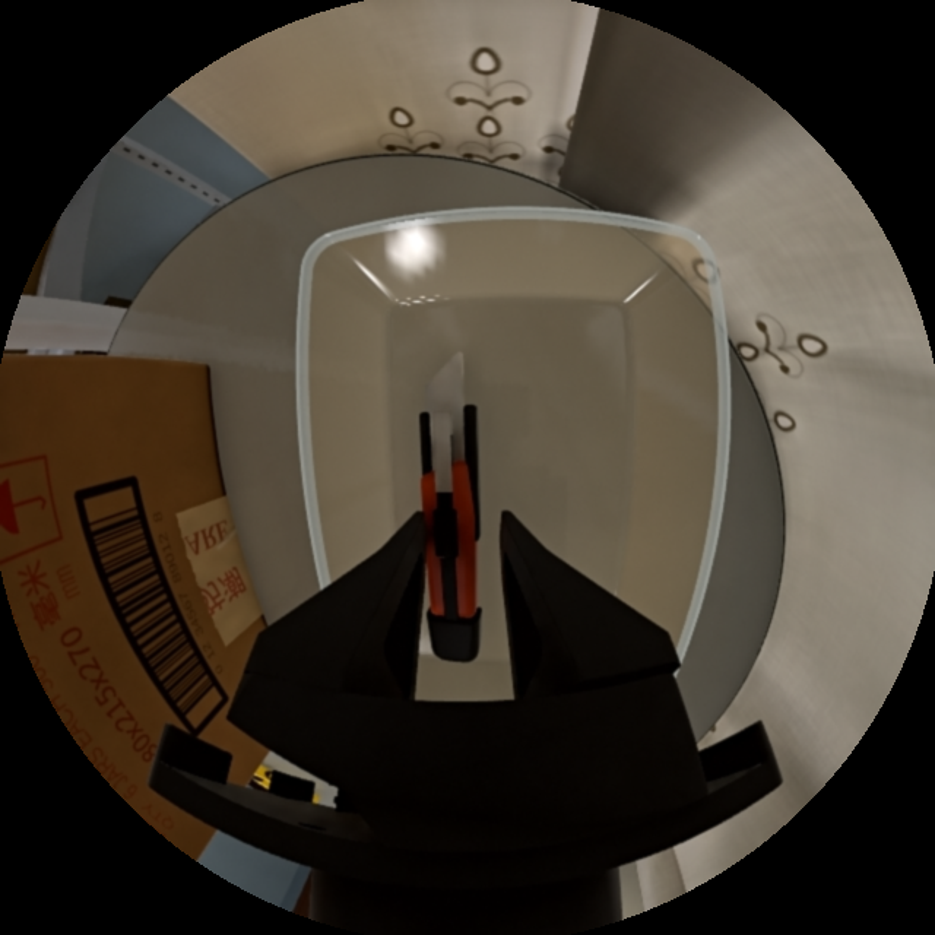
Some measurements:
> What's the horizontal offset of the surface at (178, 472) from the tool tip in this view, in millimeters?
Left: 131 millimeters.
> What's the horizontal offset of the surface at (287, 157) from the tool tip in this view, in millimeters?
Left: 96 millimeters.
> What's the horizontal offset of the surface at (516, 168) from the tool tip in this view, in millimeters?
Right: 30 millimeters.
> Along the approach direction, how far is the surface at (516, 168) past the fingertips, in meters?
Around 0.106 meters.
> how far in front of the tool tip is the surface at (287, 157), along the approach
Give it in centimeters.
Around 9.0 centimeters.
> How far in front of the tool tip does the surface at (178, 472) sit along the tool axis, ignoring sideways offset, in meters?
Around 0.005 meters.
